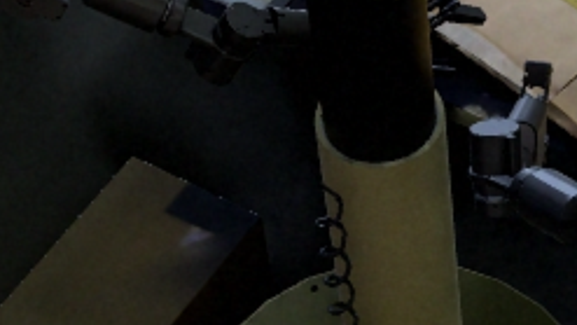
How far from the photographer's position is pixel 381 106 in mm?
2945

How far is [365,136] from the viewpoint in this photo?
2.99 m

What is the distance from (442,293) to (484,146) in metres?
0.39

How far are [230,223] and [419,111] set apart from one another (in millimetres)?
957

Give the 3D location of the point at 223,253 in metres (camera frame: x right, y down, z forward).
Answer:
(-0.100, 0.139, 3.860)

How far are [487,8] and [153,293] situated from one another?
2.436 feet

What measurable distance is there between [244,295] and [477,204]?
1064 mm

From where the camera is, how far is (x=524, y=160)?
3.03 meters

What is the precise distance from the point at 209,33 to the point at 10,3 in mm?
280

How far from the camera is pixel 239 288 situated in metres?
3.93

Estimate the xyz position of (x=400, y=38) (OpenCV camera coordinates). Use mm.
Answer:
(126, -140, 2870)

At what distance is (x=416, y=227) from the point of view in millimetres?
3116

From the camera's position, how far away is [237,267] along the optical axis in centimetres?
389.5

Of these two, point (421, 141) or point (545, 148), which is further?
point (545, 148)

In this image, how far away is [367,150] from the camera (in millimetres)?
3008

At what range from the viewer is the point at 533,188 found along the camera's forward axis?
282.2 centimetres

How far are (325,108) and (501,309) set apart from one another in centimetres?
71.4

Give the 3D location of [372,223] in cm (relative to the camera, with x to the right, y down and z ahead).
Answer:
(10.3, 7.4, 309.9)

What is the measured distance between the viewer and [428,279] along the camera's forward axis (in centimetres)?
320.4
